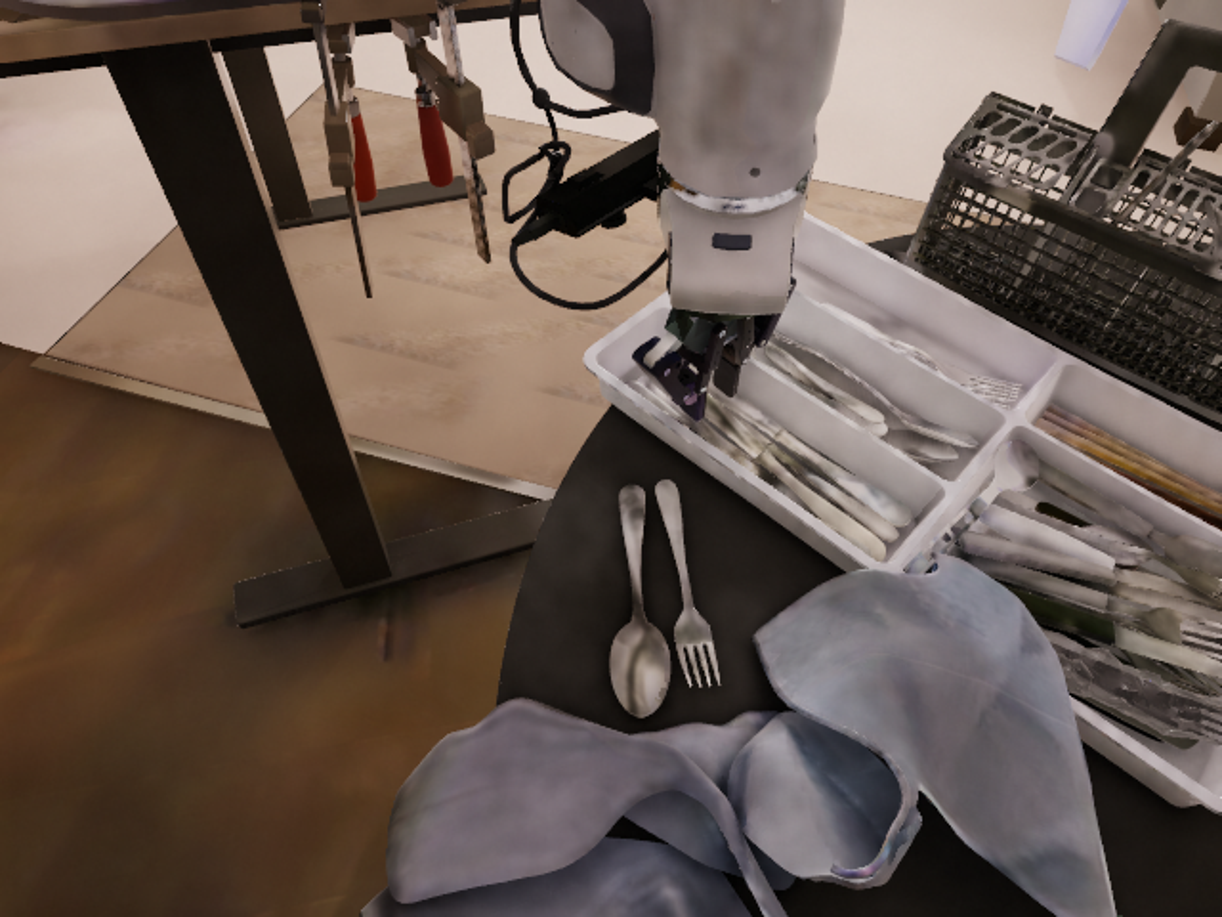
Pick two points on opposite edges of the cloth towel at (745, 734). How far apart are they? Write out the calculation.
Physical span ≈ 36.2 cm
Opposite edges: (449, 734), (1078, 734)
Span in the image = 1078 - 449 = 629 px
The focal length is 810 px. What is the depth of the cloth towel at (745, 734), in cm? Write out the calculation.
Depth = focal length × physical span / span in the image = 810 × 36.2 / 629 = 46.6 cm
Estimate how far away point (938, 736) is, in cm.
44.4
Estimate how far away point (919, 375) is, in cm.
64.8
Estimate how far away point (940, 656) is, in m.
0.467
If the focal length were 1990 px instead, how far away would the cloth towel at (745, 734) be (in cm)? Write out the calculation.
Depth = focal length × physical span / span in the image = 1990 × 36.2 / 629 = 114.5 cm
